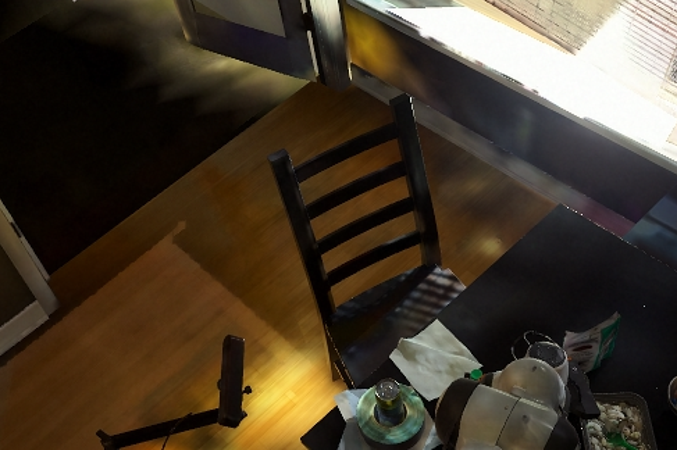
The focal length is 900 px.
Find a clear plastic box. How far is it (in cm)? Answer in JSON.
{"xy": [599, 397], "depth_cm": 197.1}
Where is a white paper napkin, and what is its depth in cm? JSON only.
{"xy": [439, 354], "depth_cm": 216.5}
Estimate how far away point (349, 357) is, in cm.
254.8
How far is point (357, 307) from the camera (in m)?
2.650
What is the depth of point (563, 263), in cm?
229.0
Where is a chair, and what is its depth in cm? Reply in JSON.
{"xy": [377, 313], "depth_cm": 262.7}
